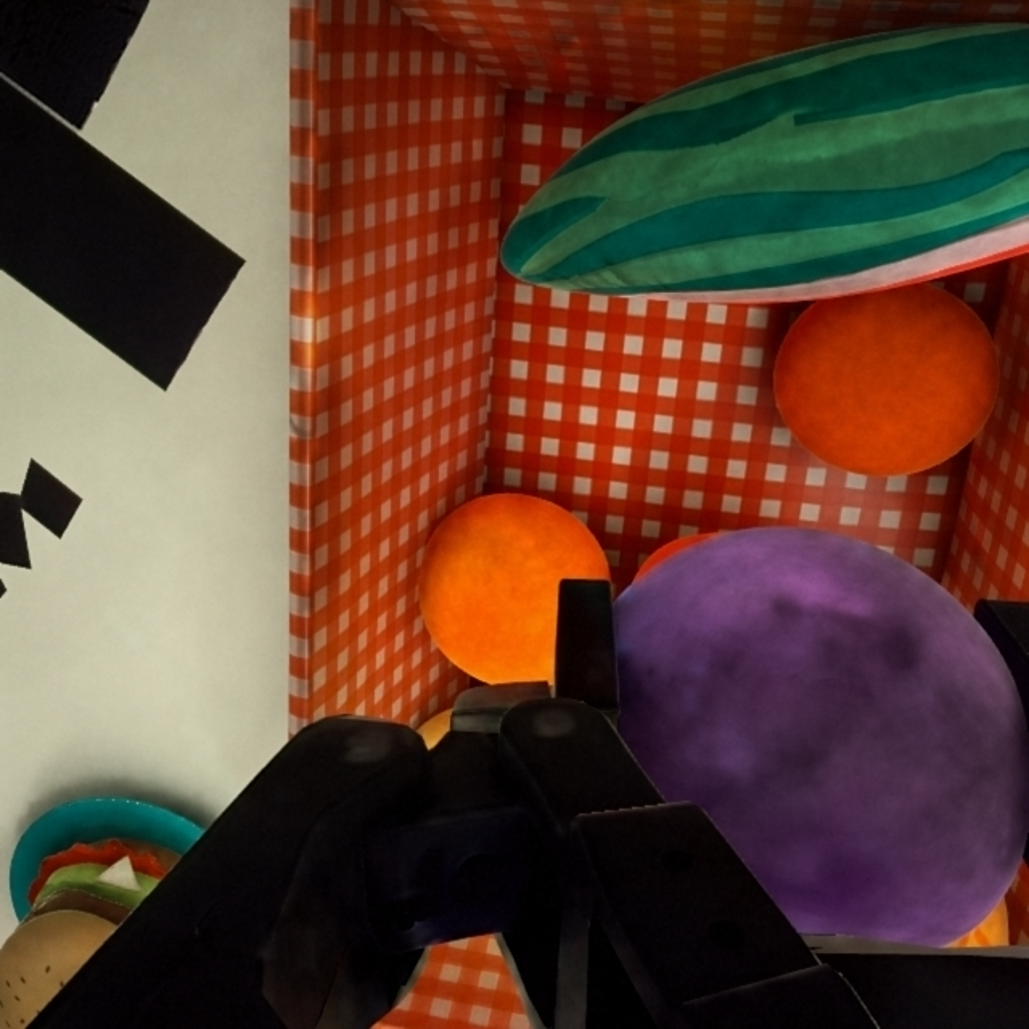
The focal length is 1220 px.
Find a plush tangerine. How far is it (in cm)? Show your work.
Pixel: (925, 354)
Endpoints: (776, 402), (998, 363)
Span in the image = sqrt((998 - 776)^2 + (402 - 363)^2) = 225 px
True span: about 5.2 cm
Depth = focal length * true span / span in the image = 1220 * 5.2 / 225 = 28.2 cm
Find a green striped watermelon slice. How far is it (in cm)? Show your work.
Pixel: (901, 142)
Endpoints: (752, 63), (789, 302)
Span in the image = sqrt((789 - 752)^2 + (302 - 63)^2) = 242 px
True span: about 4.4 cm
Depth = focal length * true span / span in the image = 1220 * 4.4 / 242 = 22.2 cm
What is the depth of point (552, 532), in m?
0.32
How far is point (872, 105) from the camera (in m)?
0.21
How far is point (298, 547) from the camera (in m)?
0.27
